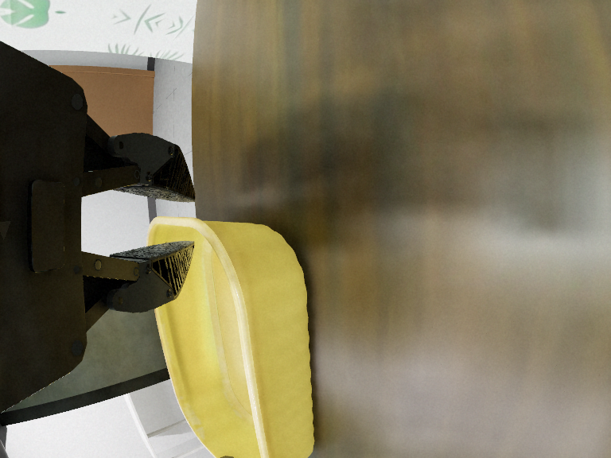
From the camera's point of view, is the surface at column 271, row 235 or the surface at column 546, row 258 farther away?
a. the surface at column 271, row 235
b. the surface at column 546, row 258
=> a
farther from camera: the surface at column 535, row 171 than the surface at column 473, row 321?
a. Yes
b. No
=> b
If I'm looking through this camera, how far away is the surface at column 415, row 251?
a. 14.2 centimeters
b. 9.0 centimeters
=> a
